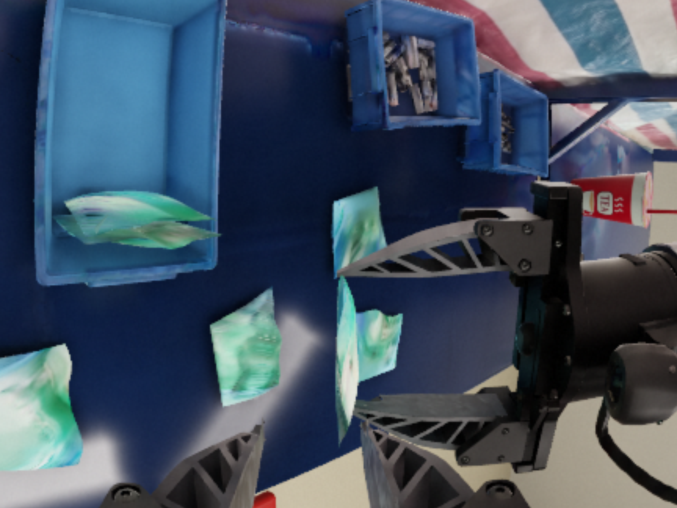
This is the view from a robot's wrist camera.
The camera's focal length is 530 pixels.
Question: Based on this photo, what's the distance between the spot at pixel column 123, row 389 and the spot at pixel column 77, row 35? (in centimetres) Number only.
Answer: 20.1

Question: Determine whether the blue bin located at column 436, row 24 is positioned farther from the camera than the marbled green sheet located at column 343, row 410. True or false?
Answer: true

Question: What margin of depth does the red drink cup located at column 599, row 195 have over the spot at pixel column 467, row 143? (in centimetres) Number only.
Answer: 26.7

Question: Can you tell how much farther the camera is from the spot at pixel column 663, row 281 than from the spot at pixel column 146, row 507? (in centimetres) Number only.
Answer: 12.3

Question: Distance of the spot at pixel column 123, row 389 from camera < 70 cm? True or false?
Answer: true

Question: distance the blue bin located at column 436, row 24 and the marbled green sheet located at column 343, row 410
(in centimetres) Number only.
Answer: 34.6

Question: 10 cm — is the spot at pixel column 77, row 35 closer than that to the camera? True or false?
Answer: false

